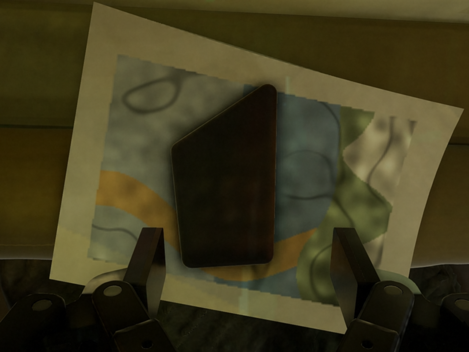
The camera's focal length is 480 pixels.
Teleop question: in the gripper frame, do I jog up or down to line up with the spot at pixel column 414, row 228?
down

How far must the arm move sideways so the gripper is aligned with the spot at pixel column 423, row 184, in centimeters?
9.3 cm to the right

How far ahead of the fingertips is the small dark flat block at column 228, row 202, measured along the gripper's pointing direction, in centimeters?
approximately 4.7 cm

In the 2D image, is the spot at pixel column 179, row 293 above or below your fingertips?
below

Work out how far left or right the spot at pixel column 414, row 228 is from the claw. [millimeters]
91 mm to the right

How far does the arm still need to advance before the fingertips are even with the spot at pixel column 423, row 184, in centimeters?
approximately 6.2 cm

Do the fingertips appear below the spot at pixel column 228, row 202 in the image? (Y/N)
Y

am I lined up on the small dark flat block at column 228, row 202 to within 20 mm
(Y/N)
Y

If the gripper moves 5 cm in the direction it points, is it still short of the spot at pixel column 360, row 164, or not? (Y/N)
Y

